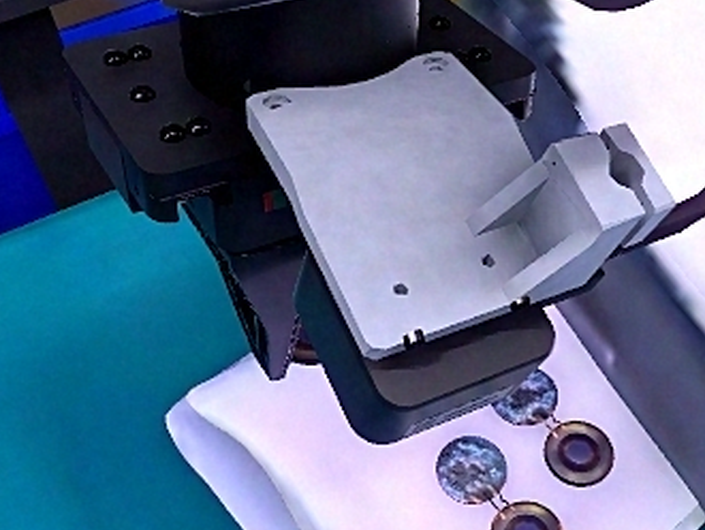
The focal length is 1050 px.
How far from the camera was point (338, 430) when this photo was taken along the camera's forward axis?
37.4 centimetres

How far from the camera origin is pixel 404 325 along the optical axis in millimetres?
196

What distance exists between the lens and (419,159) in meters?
0.214

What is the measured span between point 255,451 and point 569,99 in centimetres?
16.7

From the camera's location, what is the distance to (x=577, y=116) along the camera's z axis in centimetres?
36.6

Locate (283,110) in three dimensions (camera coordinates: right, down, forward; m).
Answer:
(-0.015, -0.033, 0.225)

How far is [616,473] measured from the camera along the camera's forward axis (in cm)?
35.7

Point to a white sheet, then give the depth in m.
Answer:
[302, 445], 0.367 m

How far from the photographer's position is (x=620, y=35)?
1.265ft

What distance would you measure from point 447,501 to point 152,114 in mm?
180

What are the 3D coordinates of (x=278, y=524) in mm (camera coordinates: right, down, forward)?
(-25, 89, 357)

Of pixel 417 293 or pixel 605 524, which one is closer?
pixel 417 293

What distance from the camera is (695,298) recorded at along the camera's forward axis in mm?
316

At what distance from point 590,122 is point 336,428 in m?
0.140

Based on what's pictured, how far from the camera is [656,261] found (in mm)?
329
